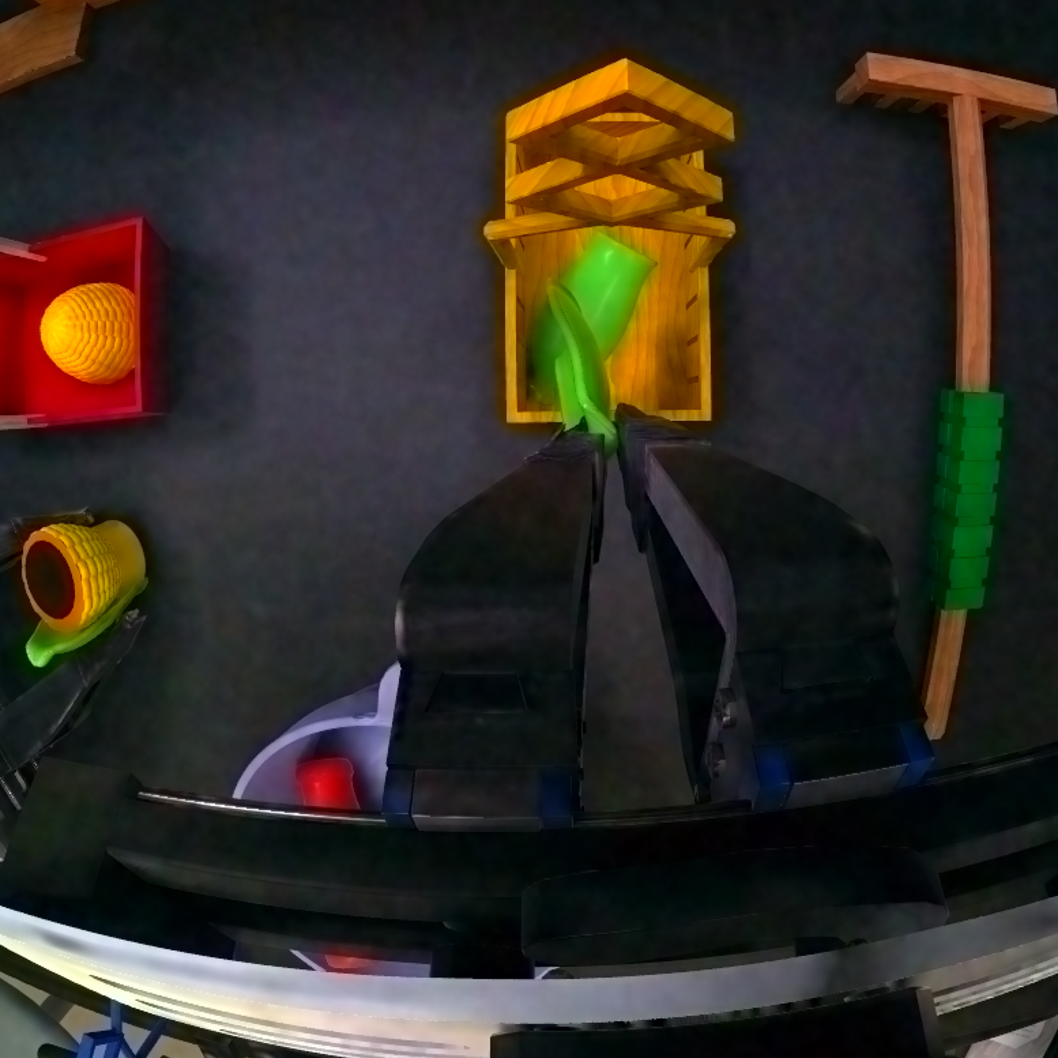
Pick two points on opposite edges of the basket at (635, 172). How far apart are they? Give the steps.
Real size ≈ 5.7 cm
Edges: (488, 242), (729, 238)
Size in the image = √((729 - 488)² + (242 - 238)²) = 241 px
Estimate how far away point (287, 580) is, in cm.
23.6
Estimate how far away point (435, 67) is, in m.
0.221
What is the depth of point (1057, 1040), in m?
0.251
